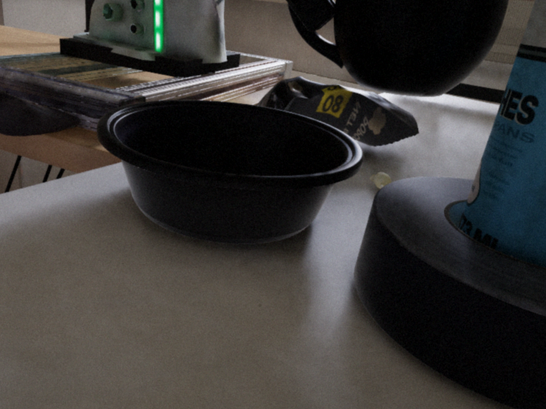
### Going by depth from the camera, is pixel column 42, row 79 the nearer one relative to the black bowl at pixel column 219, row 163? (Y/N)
N.

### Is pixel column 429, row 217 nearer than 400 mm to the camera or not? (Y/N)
Y.

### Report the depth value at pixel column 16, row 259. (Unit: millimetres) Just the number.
235

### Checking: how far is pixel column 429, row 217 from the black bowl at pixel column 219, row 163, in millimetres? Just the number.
204

